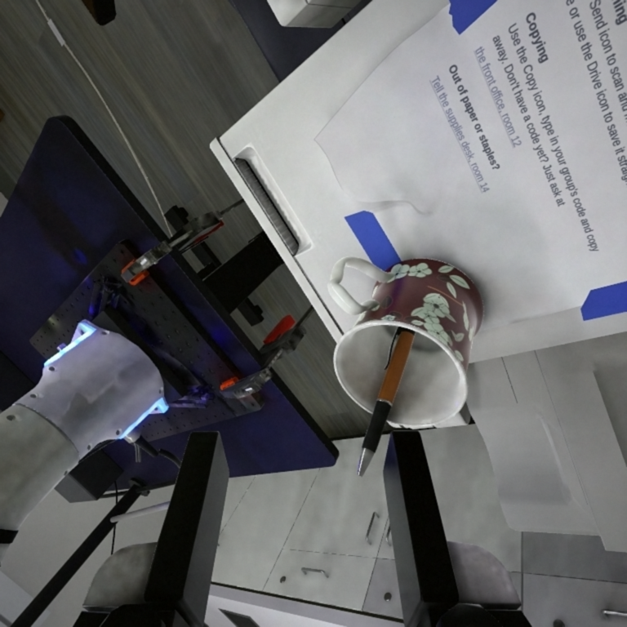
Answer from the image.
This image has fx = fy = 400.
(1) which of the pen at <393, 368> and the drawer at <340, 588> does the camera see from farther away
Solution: The drawer.
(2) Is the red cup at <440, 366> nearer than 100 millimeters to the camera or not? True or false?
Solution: False.
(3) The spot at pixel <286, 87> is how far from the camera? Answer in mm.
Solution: 290 millimeters.
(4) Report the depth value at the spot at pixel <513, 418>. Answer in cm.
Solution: 43.2 centimeters.
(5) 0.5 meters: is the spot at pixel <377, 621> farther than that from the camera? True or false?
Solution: True.
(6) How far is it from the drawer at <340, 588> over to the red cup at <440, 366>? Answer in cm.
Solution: 129.1 centimeters.
